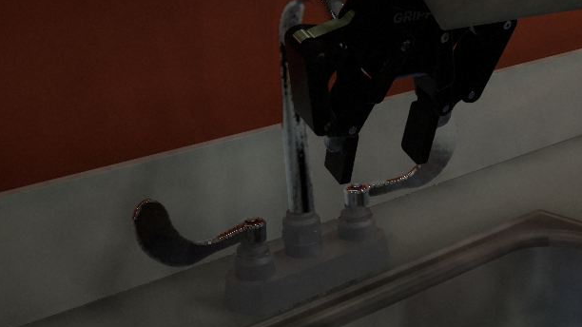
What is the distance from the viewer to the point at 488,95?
2.717 ft

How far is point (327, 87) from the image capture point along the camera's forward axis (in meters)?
0.395

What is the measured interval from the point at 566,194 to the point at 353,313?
30.6 cm

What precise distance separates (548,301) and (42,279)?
0.426 m

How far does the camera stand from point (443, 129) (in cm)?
64.1

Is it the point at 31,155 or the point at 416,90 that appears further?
the point at 31,155

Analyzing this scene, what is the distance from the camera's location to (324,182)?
721 mm

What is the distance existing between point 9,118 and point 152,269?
17.1cm

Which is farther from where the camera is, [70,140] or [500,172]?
[500,172]

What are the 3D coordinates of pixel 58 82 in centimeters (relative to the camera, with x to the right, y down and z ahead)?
(-17.7, -6.2, 57.2)

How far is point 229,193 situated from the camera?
662 mm

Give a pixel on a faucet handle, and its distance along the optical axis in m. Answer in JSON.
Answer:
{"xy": [164, 241], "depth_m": 0.509}

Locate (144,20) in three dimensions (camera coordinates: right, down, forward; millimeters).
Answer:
(-118, -115, 601)

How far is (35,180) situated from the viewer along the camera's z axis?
0.577 m

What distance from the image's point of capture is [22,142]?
0.565 m

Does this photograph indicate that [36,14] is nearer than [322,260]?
Yes

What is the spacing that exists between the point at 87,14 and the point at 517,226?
407 mm

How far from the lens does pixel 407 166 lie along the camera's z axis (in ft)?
2.556
